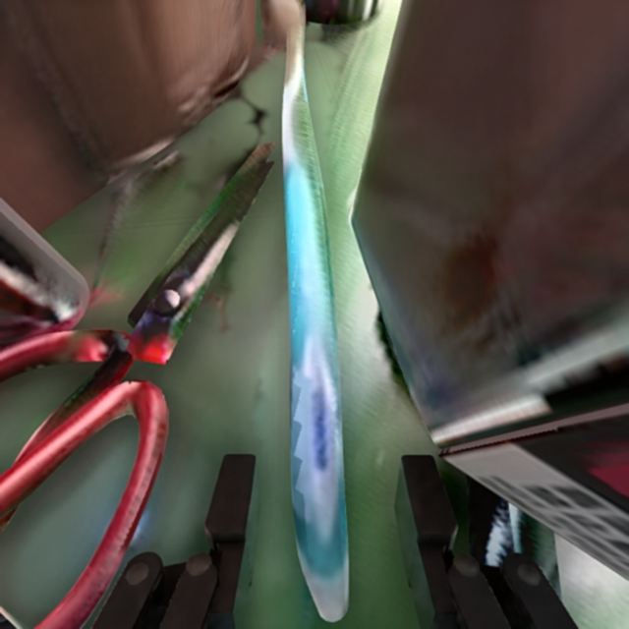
(1) Based on this photo, what's the distance between the surface at column 219, row 533 and the red scissors @ column 203, row 243 (inches)?
Solution: about 3.0 in
(2) the red scissors @ column 203, row 243 further than 2.4 in from cam
Solution: yes
(3) Depth comparison between the surface at column 6, row 192 and the surface at column 495, row 581: which is farther?
Solution: the surface at column 6, row 192
(4) Is the gap between the camera and the surface at column 370, row 50 smaller than 4 in?
Solution: no
